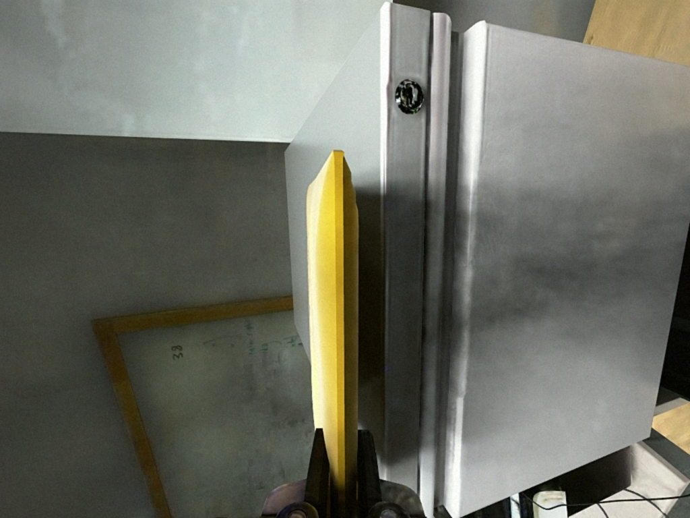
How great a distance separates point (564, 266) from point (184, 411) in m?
1.25

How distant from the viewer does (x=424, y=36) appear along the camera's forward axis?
6.76 inches

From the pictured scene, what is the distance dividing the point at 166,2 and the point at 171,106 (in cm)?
14.8

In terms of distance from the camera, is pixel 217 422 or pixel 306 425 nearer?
pixel 217 422

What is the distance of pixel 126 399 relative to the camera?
97.7cm

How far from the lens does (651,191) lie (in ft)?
0.86

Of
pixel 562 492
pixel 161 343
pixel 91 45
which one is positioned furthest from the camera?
pixel 161 343

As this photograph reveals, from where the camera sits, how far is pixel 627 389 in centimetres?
30.1

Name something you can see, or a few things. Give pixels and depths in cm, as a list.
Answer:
- yellow padded envelope (335,361): 8.3 cm

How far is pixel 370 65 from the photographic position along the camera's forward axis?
0.19 meters

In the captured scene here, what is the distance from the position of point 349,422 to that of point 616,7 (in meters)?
0.95

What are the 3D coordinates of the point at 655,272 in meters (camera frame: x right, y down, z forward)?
(0.302, 0.013, 0.283)

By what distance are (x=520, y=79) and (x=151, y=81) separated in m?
0.56

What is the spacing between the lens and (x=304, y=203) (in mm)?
433

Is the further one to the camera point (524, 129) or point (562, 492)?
point (562, 492)

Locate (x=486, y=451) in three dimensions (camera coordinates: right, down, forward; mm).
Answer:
(120, 164, 248)

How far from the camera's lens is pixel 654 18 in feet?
1.81

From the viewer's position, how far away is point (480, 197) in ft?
0.67
